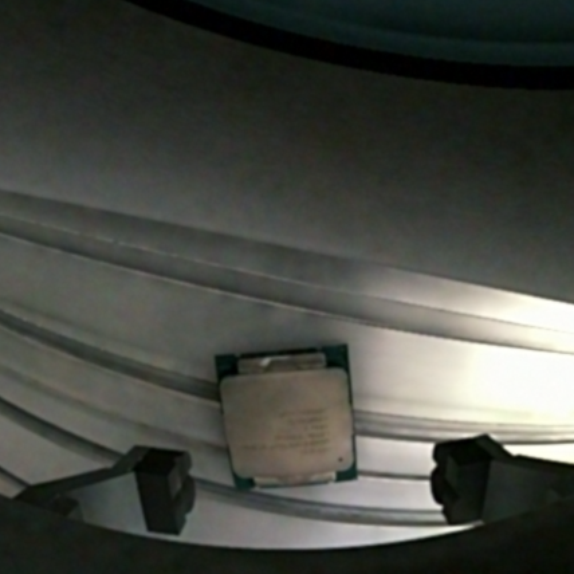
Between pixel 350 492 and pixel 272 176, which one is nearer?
pixel 272 176

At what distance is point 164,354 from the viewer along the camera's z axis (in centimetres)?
12.5

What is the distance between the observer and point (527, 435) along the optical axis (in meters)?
0.130

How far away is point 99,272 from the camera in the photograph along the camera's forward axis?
0.125 metres

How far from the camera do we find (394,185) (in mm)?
31

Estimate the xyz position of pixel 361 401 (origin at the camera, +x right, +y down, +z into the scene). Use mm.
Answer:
(25, 40, 123)

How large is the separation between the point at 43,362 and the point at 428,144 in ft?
0.514

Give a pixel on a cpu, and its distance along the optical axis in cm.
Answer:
(278, 421), 11.9 cm

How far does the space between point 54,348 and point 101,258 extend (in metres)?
0.045

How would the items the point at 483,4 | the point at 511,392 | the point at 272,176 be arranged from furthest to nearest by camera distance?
the point at 511,392 → the point at 272,176 → the point at 483,4

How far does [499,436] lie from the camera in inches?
5.12

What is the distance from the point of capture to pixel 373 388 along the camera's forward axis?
0.123m

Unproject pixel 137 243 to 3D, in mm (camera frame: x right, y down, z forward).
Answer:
(-54, -15, 125)

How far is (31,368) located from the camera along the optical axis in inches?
5.01

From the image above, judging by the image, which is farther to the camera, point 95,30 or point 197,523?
point 197,523

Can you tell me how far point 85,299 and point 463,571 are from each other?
0.137 meters

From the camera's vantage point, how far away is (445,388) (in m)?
0.122

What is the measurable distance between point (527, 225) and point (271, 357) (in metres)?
0.097
